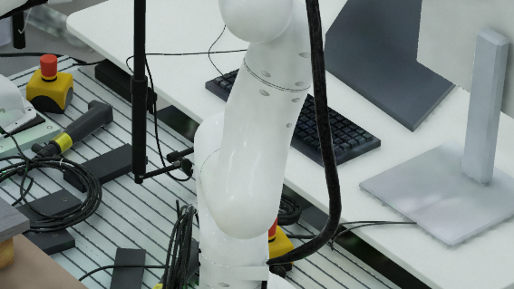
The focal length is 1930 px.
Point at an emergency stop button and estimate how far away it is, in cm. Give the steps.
Location: (43, 90)
Edges: (31, 76), (73, 96)
Span in pixels = √((73 − 31)² + (96 − 76)²) = 47 px
True span ≈ 9.4 cm
Distance = focal length × true span / span in pixels = 1930 × 9.4 / 47 = 386.0 cm
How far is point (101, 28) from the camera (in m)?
3.93
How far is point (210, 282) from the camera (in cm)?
309.2
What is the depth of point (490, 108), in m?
3.41
